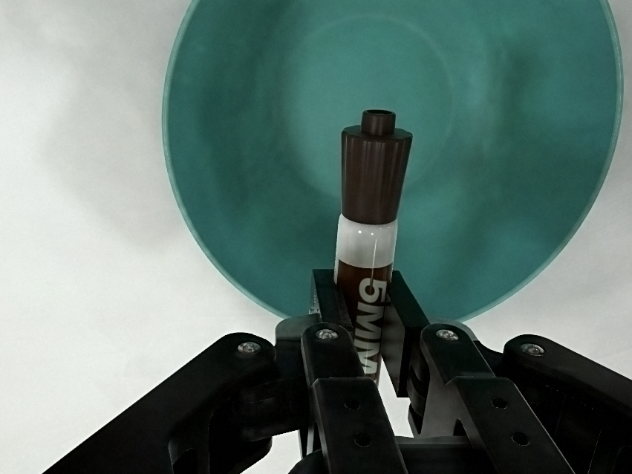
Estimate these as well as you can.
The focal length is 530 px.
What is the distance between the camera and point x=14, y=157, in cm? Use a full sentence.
The camera is separated from point x=14, y=157 by 25.0 cm.
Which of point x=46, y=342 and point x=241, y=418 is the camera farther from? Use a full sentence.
Given point x=46, y=342 and point x=241, y=418, the farther one from the lens is point x=46, y=342.
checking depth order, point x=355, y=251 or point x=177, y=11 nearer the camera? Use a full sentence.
Comparing how far point x=355, y=251 and point x=177, y=11 are from the camera, the nearer is point x=355, y=251.
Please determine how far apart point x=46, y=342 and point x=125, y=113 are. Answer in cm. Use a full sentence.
Point x=46, y=342 and point x=125, y=113 are 13.9 cm apart.
